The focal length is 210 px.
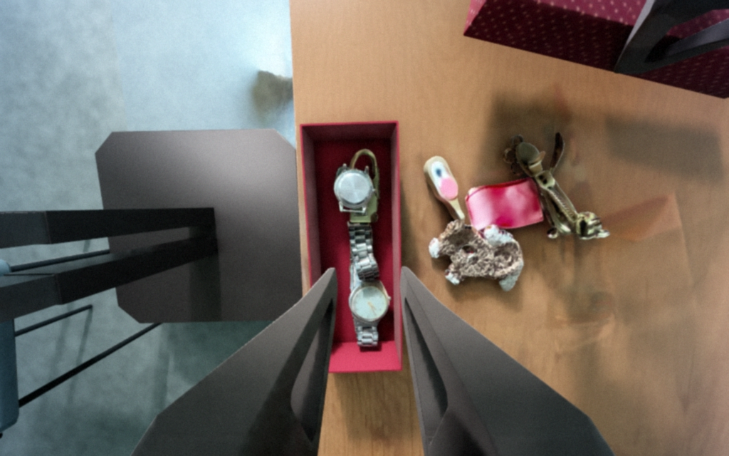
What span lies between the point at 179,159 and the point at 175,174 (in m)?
0.05

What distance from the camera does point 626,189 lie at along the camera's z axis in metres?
0.18

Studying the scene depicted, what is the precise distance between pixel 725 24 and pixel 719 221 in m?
0.18

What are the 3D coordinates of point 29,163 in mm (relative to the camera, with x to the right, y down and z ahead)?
(-1390, -267, 879)

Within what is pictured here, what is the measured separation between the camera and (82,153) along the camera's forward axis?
875 mm

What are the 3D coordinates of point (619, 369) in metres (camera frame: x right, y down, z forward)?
(0.234, 0.130, 0.195)

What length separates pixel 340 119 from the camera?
0.17m

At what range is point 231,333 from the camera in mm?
966

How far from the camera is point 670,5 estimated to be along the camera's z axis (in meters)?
0.08

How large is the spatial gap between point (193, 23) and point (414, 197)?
1.23m

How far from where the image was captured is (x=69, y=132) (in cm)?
86.6

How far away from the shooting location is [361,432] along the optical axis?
201 mm

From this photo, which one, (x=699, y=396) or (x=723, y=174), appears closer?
(x=723, y=174)

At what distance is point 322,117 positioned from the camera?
0.17 m

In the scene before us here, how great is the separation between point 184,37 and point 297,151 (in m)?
1.15

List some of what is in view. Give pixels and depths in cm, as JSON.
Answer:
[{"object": "silver watch", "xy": [370, 301], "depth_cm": 17.4}, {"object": "pink pouch", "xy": [500, 204], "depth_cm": 16.9}, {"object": "green combination padlock", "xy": [369, 204], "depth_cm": 16.3}]

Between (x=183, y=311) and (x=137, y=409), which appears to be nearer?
(x=183, y=311)

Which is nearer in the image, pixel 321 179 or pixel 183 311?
pixel 321 179
